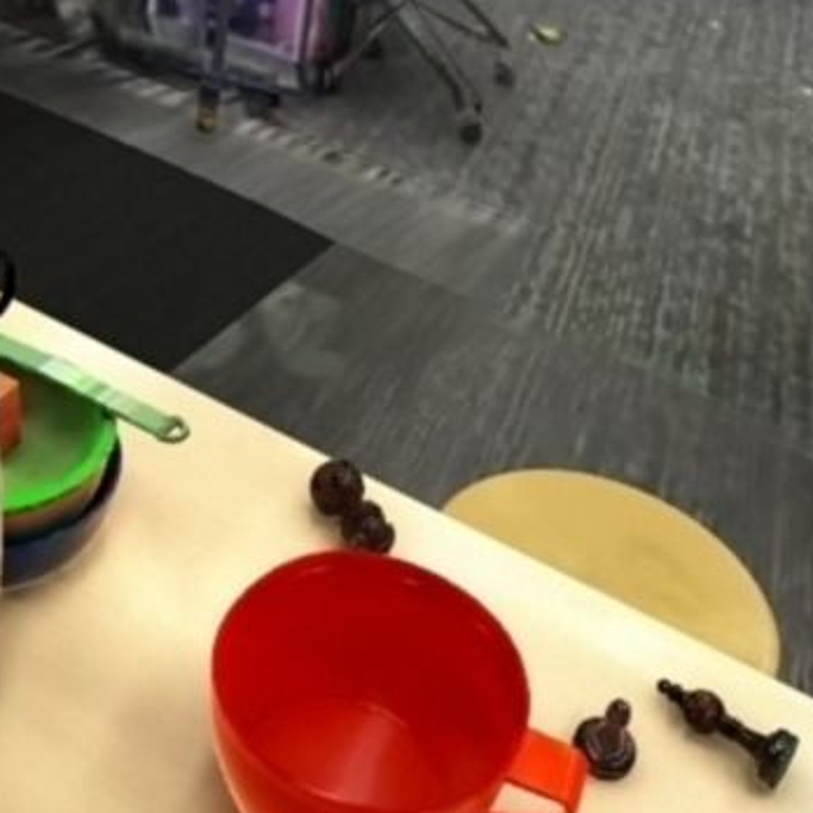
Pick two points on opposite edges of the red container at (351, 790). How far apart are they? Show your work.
Actual size ≈ 13.6 cm
Edge pixels: (213, 729), (529, 705)
Apparent size = √((529 − 213)² + (729 − 705)²) = 317 px
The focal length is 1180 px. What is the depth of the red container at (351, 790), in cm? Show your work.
Depth = focal length × actual size / apparent size = 1180 × 13.6 / 317 = 50.6 cm
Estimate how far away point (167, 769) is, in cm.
54.0
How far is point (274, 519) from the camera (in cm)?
68.7
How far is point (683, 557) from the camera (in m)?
1.168
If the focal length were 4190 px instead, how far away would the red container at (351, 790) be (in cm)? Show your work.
Depth = focal length × actual size / apparent size = 4190 × 13.6 / 317 = 179.8 cm
